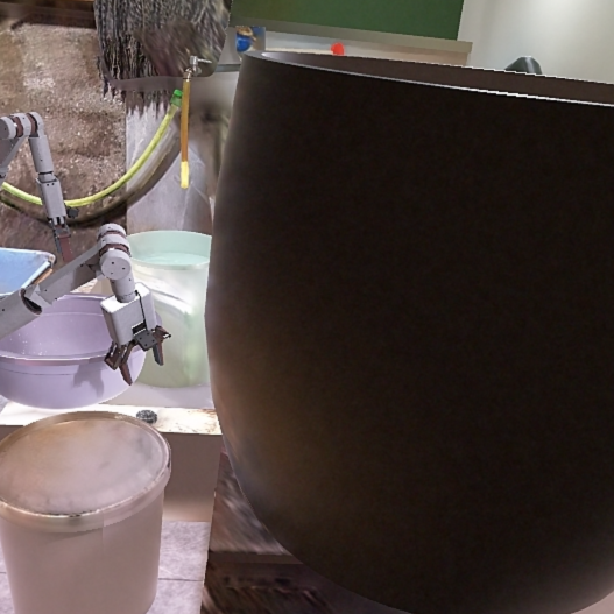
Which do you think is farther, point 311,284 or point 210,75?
point 210,75

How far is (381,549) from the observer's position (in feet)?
2.055

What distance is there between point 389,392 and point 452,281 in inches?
4.41

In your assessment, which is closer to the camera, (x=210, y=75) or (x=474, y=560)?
(x=474, y=560)

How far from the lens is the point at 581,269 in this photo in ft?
1.590

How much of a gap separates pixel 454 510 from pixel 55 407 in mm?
965

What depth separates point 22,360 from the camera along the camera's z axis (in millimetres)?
1201

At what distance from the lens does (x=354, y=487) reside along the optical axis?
0.602 meters

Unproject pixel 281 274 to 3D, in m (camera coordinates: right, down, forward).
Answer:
(-0.023, -0.030, 0.590)

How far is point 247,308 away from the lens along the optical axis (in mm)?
640

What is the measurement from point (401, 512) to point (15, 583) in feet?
2.677

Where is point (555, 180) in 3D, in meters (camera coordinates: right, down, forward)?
(0.182, -0.093, 0.471)

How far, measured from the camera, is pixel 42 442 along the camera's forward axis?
45.74 inches

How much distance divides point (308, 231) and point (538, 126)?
0.202m

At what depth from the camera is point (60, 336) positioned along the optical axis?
155.7 cm

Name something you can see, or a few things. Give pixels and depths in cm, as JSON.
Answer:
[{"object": "yellow-green hose", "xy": [93, 197], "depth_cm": 200.6}, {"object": "beige-brown bucket", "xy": [70, 477], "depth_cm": 108.1}, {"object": "orange hose", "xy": [184, 164], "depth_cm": 184.4}, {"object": "large dark barrel", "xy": [446, 408], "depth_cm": 53.5}]

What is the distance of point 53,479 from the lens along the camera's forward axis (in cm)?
107.2
